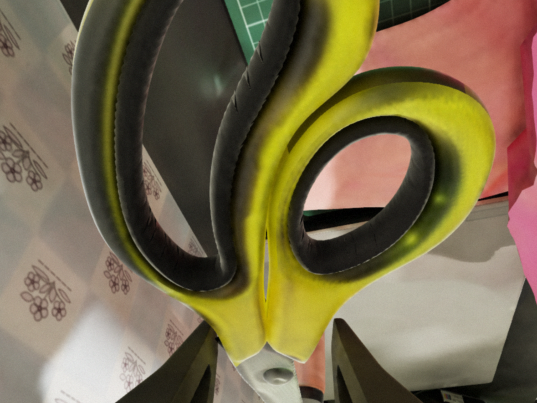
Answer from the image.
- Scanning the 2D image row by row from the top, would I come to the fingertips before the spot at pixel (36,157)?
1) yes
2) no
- 2
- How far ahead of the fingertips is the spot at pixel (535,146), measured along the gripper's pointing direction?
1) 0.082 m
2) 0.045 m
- 1
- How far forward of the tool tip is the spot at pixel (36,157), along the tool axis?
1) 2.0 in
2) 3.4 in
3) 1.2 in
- 2
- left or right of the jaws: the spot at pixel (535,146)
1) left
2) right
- 2
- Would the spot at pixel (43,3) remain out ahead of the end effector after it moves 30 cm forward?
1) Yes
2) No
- 2
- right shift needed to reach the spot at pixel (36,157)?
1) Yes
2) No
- 2
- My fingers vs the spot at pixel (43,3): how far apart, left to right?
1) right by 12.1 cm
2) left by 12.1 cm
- 2
